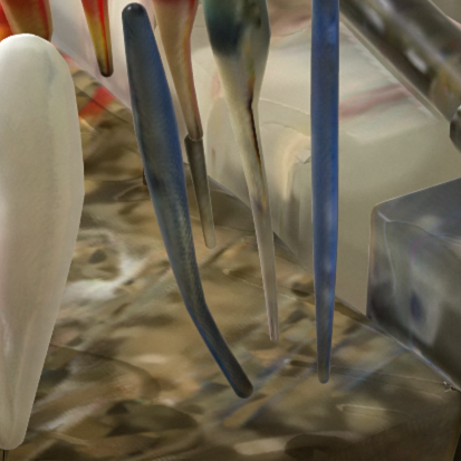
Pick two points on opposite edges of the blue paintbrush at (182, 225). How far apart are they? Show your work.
True span ≈ 8.1 cm
Opposite edges: (122, 10), (225, 378)
Span in the image = sqrt((225 - 122)^2 + (378 - 10)^2) = 382 px
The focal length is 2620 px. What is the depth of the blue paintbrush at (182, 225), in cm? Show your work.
Depth = focal length * true span / span in the image = 2620 * 8.1 / 382 = 55.6 cm
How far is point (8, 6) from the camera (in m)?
0.612
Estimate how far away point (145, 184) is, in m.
0.630
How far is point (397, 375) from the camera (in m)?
0.564
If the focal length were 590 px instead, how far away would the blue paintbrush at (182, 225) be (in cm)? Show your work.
Depth = focal length * true span / span in the image = 590 * 8.1 / 382 = 12.5 cm
